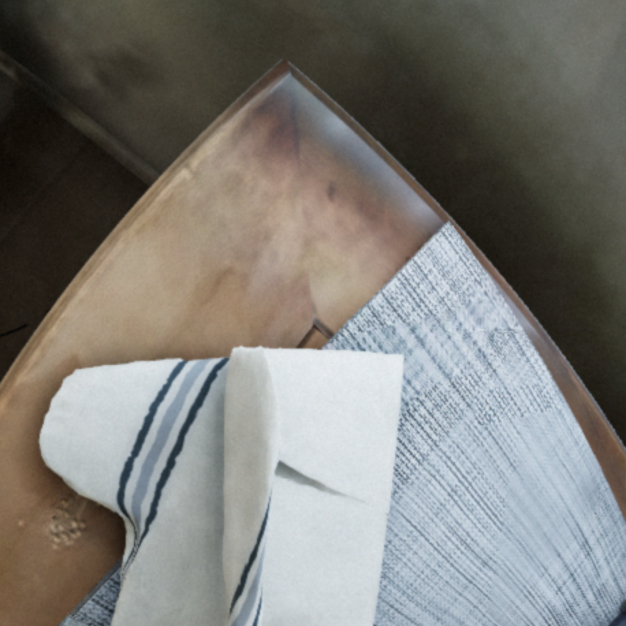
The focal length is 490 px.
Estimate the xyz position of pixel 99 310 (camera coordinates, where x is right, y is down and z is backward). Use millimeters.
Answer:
(-76, -2, -162)

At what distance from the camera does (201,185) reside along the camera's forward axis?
17.6cm

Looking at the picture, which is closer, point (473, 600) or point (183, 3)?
point (473, 600)

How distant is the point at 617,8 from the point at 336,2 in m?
0.154

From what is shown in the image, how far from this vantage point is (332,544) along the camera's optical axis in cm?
18.1

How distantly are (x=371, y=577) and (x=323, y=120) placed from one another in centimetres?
19.6

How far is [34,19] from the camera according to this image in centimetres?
46.0

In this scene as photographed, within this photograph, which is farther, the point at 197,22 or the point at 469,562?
the point at 197,22

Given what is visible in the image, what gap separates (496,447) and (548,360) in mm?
57

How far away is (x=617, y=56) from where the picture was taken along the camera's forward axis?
0.542 ft

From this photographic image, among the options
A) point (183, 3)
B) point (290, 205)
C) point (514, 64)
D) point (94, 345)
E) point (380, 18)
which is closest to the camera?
point (94, 345)

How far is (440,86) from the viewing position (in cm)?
25.6

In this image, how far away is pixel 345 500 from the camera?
18.4cm

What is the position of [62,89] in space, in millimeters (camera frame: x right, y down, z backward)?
(-372, -354, -626)

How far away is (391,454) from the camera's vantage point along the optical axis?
0.634 feet

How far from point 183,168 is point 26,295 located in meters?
0.642

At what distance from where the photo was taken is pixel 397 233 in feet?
0.676
